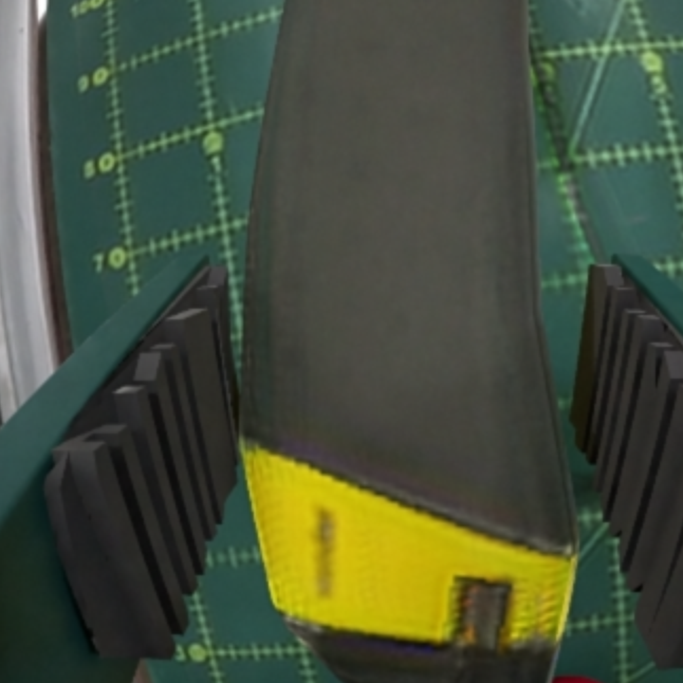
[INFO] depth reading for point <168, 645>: 0.050 metres
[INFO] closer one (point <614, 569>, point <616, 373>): Point <616, 373>
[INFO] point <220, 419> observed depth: 0.071 metres
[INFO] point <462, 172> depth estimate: 0.070 metres
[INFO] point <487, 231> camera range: 0.069 metres
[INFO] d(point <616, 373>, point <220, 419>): 0.044 metres
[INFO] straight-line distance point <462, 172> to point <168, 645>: 0.057 metres
